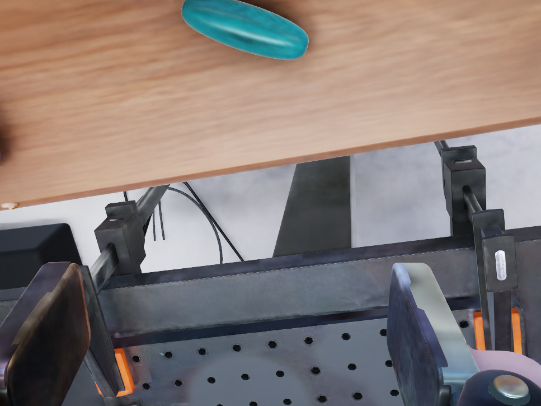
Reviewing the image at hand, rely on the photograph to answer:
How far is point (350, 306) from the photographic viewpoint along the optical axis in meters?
0.385

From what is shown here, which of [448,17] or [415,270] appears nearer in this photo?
[415,270]

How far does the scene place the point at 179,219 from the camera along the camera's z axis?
4.024 ft

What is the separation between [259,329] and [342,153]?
13.7 cm

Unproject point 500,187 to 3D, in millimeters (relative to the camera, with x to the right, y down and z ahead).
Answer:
(446, -29, 1099)

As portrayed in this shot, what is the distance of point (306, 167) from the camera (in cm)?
80.7

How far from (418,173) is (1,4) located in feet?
2.957

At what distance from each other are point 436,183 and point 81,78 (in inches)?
35.01

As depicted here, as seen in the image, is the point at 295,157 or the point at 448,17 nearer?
the point at 448,17

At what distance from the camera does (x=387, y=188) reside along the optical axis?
3.714 feet

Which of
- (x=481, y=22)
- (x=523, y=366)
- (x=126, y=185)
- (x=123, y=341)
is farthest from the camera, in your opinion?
(x=123, y=341)

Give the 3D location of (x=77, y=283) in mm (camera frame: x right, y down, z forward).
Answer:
(-41, 17, 120)

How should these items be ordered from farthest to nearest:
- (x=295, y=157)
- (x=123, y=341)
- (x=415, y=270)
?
1. (x=123, y=341)
2. (x=295, y=157)
3. (x=415, y=270)

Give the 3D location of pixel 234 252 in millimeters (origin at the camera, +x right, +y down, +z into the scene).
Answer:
(-78, 109, 1240)

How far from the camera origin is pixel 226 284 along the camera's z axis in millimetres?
390

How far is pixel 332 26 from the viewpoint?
311mm

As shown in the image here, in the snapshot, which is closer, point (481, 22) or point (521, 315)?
point (481, 22)

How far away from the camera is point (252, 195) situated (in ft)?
3.870

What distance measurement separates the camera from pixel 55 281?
11.1cm

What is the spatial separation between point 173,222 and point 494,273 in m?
0.977

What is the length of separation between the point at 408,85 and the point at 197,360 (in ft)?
0.774

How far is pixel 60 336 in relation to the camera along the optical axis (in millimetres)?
110

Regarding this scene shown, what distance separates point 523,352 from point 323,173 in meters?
0.433
